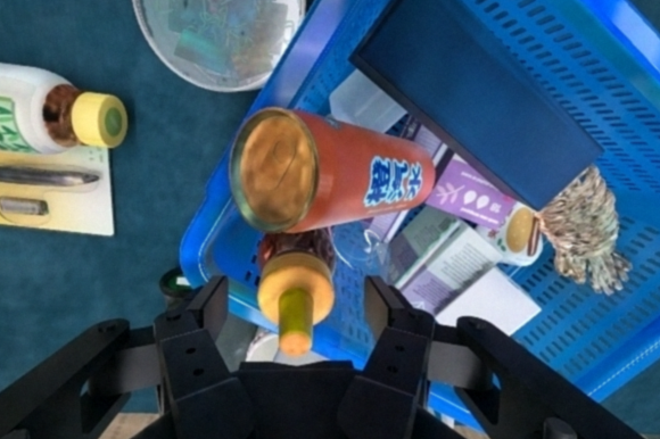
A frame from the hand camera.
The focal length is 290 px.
Which is the more faraway one, the orange can seen at column 340, row 175 or the white bottle seen at column 10, row 101?
Answer:
the white bottle
Ignore everything else; how wide is the orange can seen at column 340, row 175, in mm?
Answer:
48 mm
Distance of the blue box seen at column 550, row 146 from the lens, in mm?
Answer:
179 mm
Tell me the distance between the orange can seen at column 340, row 175 and the white bottle seen at column 10, row 101. Answer in mm.
Answer:
223 mm
